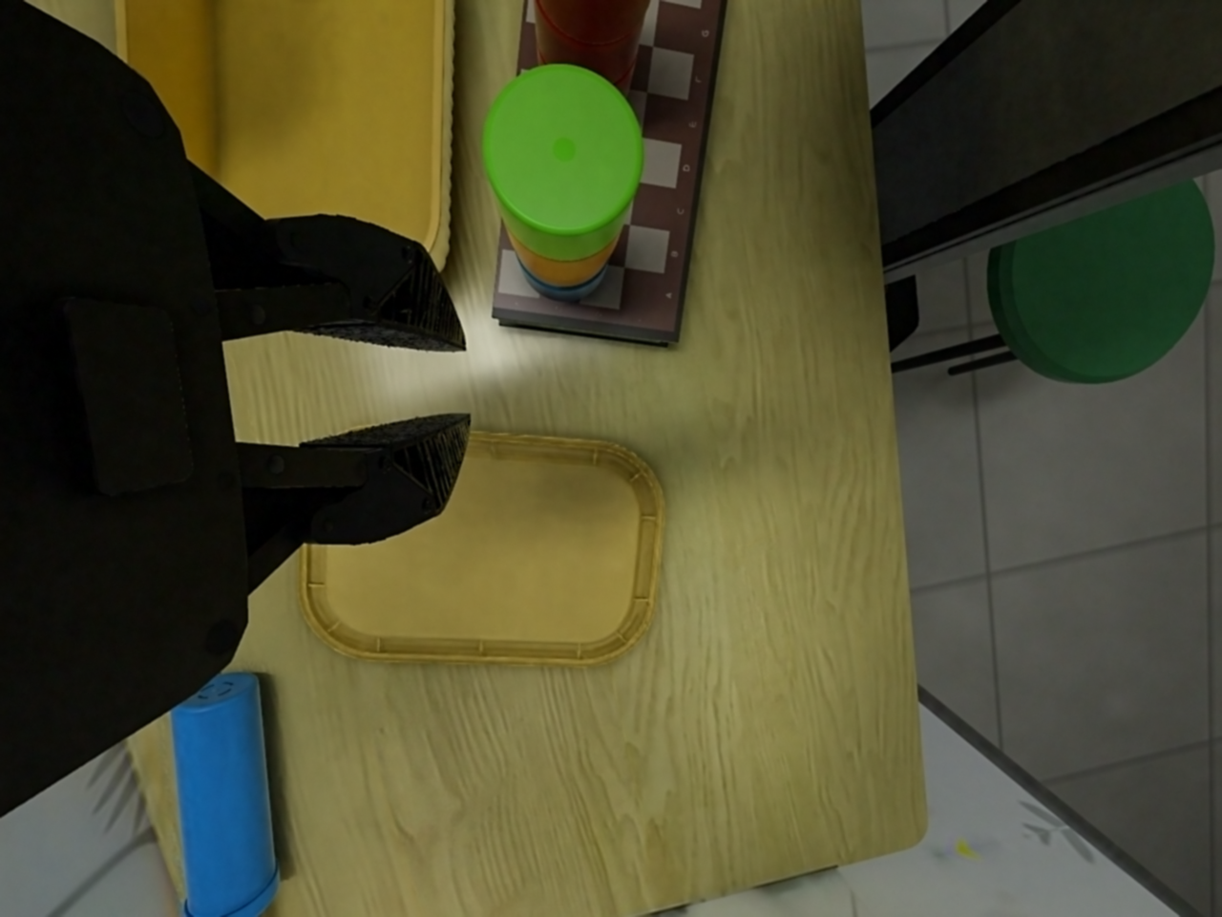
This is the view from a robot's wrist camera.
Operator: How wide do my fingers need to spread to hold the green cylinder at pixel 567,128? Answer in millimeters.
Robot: Somewhere near 54 mm.
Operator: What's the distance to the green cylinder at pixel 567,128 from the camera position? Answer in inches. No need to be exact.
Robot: The depth is 7 in.
